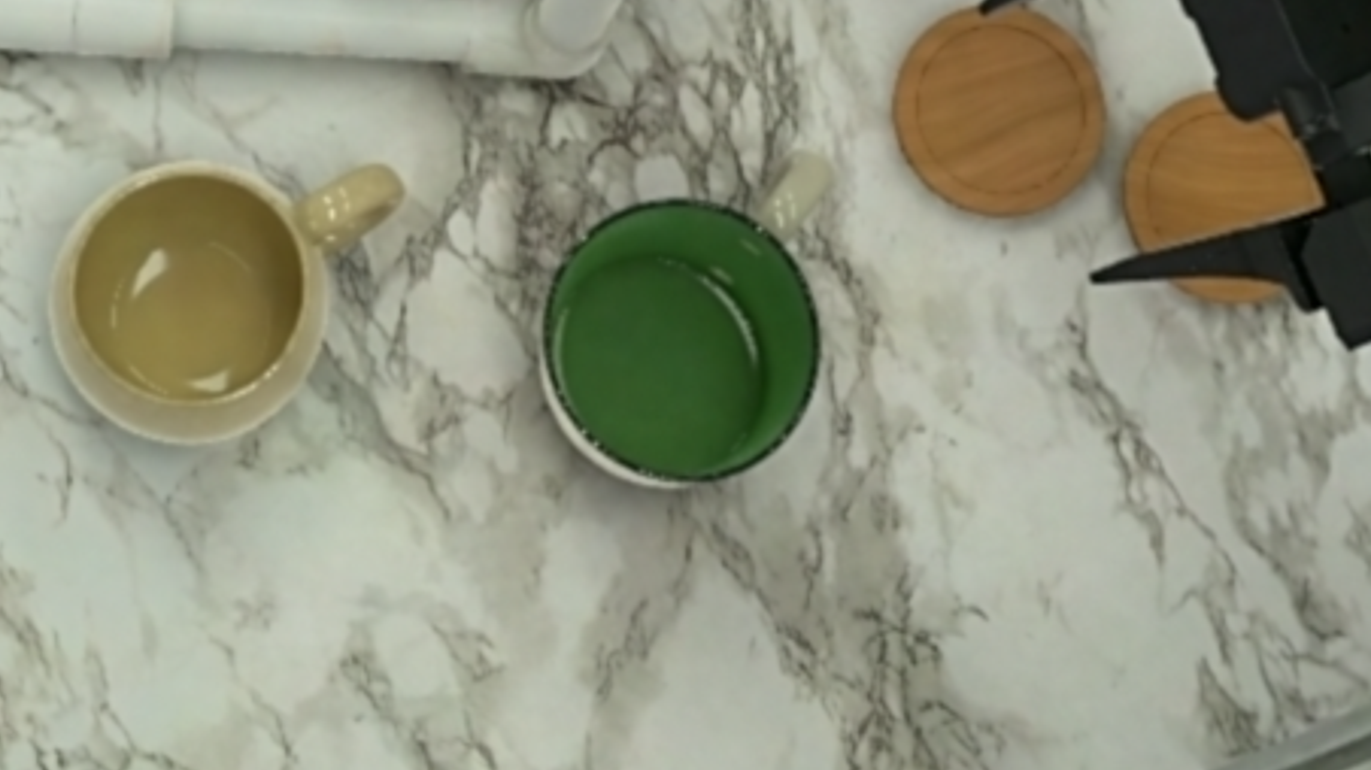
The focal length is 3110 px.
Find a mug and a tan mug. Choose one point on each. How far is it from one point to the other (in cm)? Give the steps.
Mug: at (708, 338), depth ≈ 121.9 cm
Tan mug: at (138, 304), depth ≈ 119.3 cm
Gap across the image ≈ 22.0 cm
Depth gap = 121.9 − 119.3 = 2.6 cm
Straight-line distance = √(gap across the image² + depth gap²) = √(22.0² + 2.6²) = 22.2 cm
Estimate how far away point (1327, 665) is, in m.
1.237
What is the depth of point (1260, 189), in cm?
126.3
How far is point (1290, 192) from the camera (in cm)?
126.5
